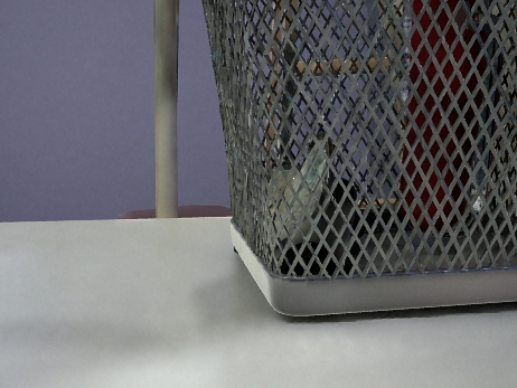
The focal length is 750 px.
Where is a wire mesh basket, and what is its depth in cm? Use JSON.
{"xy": [384, 273], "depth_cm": 13.8}
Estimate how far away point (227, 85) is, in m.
0.153
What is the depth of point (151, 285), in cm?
17.1
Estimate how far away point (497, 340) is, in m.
0.127
